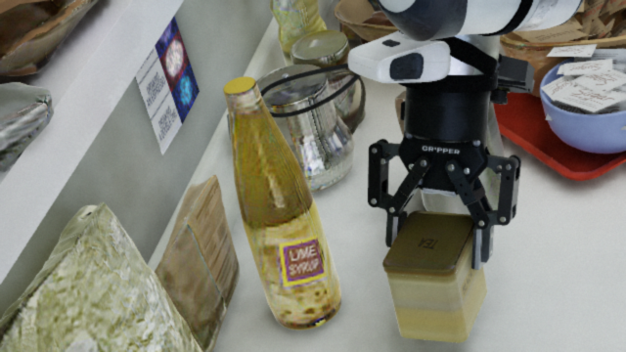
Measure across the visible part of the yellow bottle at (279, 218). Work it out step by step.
Physical size: about 7.4 cm
Edges: (244, 229), (316, 207)
Apparent size = sqrt((316 - 244)^2 + (229 - 207)^2) = 75 px
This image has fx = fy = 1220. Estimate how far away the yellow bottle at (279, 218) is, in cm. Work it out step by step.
Depth = focal length * physical size / apparent size = 1220 * 7.4 / 75 = 120.4 cm
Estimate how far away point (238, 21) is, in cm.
153.3
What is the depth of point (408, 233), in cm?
113.0
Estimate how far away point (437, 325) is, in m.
1.115
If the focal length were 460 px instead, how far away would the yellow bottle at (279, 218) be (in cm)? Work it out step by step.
Depth = focal length * physical size / apparent size = 460 * 7.4 / 75 = 45.4 cm
